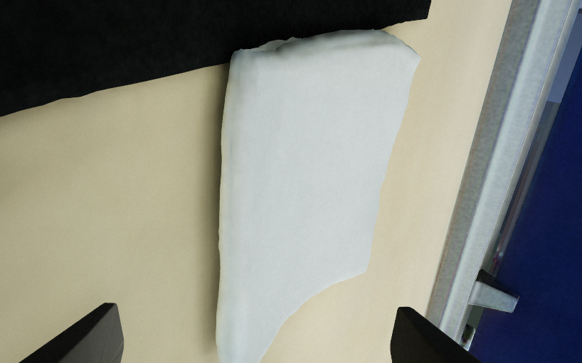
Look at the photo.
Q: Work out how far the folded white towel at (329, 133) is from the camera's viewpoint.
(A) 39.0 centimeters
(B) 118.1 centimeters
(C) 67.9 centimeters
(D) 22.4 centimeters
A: (D)
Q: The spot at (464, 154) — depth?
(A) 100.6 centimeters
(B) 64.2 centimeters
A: (B)
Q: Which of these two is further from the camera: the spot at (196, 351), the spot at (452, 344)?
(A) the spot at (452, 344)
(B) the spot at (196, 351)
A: (B)
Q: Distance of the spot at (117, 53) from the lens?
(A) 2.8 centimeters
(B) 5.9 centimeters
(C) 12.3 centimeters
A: (C)
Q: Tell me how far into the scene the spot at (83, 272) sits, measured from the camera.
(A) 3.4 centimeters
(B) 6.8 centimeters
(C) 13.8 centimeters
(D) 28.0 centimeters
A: (C)
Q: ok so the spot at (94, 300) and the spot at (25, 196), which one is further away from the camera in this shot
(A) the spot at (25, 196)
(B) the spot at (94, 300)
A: (B)
